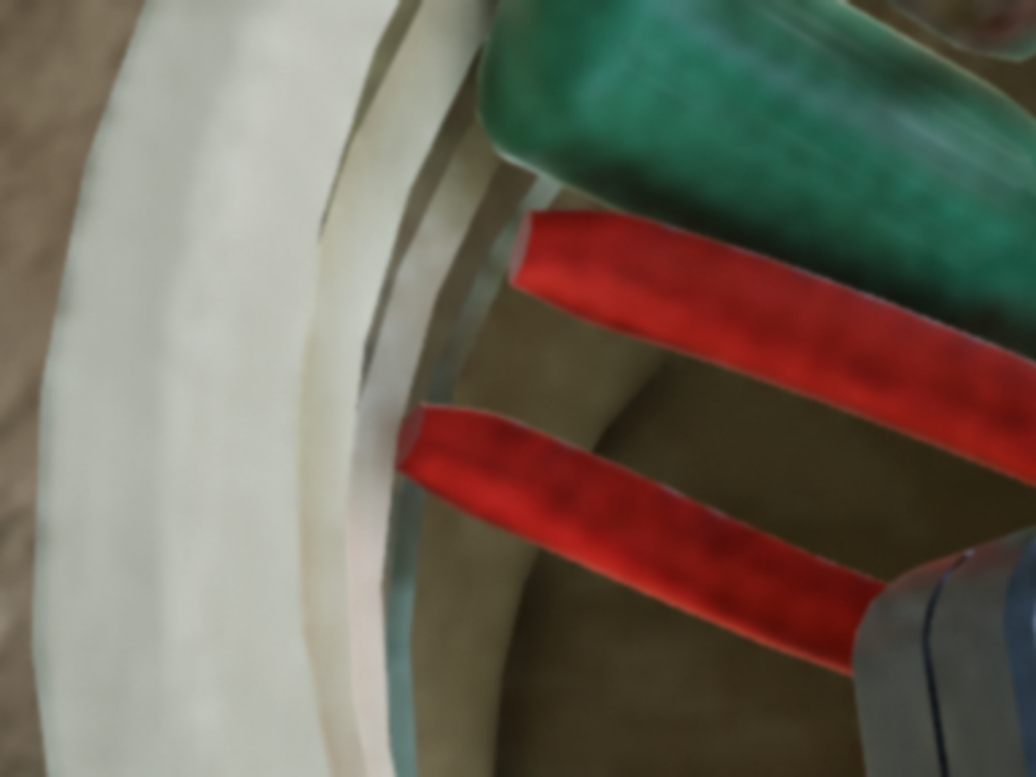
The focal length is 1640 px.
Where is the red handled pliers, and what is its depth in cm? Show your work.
Location: (891, 370)
Edges: (784, 388), (825, 278)
Size in the image = √((825 − 784)² + (388 − 278)²) = 117 px
Actual size ≈ 1.3 cm
Distance from the camera = focal length × actual size / size in the image = 1640 × 1.3 / 117 = 18.2 cm
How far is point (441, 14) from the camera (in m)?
0.177
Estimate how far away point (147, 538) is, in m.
0.126
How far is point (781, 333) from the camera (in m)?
0.175
